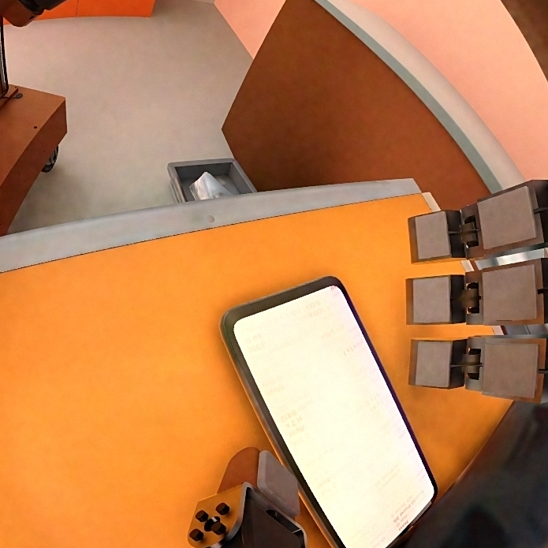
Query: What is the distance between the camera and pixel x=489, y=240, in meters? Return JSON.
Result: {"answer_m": 0.128}
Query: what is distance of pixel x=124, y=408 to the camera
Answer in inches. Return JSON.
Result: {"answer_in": 4.5}
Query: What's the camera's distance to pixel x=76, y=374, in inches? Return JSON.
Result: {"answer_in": 4.3}
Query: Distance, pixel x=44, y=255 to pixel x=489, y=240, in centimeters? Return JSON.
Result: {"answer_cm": 22.4}
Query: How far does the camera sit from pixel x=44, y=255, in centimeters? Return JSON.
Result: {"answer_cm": 12.0}
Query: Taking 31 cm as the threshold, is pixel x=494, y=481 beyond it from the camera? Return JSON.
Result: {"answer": false}
